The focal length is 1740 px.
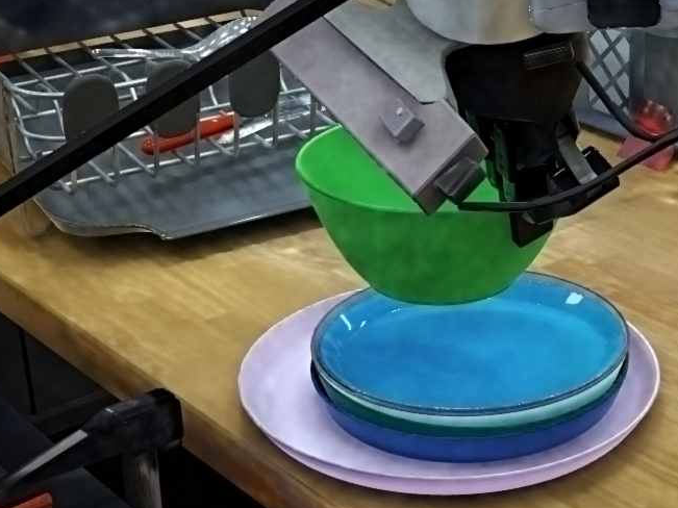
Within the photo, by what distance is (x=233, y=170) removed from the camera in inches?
51.76

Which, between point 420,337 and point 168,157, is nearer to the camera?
point 420,337

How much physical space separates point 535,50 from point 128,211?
0.55m

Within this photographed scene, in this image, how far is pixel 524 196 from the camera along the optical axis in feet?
2.85

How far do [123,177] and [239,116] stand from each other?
12.5 cm

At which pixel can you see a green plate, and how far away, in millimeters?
(441, 429), 931 millimeters

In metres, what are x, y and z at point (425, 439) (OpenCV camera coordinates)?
(0.047, 0.100, 0.936)

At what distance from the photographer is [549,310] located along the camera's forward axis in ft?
3.47

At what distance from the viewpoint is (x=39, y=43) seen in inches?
58.77

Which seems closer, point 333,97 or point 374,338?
point 333,97

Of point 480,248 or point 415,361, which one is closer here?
point 480,248

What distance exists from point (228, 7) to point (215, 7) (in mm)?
13

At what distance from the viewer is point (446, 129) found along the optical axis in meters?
0.72

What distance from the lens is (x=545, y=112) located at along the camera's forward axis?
793mm

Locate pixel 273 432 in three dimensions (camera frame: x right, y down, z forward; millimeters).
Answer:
(-37, 101, 985)

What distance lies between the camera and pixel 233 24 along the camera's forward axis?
1.49 meters

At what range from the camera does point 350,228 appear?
3.005 ft

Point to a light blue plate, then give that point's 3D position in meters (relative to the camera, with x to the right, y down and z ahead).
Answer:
[536, 413], at (0.106, 0.086, 0.932)

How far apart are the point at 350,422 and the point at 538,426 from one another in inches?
4.15
